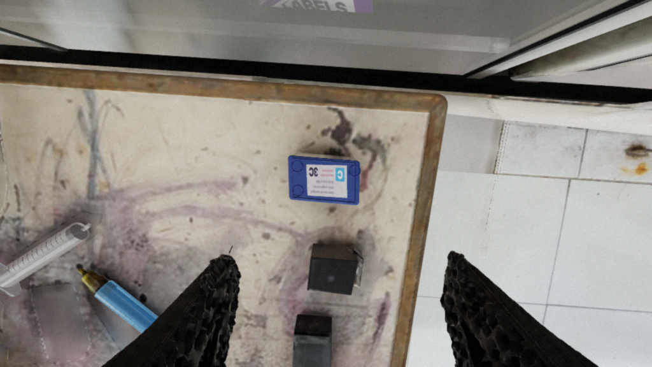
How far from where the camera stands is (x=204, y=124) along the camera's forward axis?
23.0cm

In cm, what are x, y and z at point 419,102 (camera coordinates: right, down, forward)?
(6.6, -5.7, 22.5)

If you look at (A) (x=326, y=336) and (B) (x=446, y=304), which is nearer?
(B) (x=446, y=304)

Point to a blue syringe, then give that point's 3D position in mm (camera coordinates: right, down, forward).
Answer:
[144, 319], at (-138, 103, 241)

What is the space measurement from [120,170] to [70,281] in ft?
0.333

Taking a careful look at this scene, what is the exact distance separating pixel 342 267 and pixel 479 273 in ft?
0.447

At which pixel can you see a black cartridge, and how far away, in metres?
(342, 276), 0.217 metres

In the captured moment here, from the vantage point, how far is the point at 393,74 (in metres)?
0.654

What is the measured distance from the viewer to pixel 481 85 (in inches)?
27.90

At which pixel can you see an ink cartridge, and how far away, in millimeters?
(307, 179), 194 millimeters

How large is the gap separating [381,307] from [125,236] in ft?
0.675

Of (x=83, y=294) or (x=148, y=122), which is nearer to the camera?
(x=148, y=122)

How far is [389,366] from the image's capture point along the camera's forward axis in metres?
0.257

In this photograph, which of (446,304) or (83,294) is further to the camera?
(83,294)

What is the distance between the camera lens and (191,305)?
0.075 meters

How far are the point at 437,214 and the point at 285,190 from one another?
78.4cm

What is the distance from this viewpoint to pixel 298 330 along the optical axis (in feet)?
0.762

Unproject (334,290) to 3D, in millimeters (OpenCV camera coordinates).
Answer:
(6, 73, 218)

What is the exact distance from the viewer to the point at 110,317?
0.255 metres

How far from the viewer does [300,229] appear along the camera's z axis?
0.241m
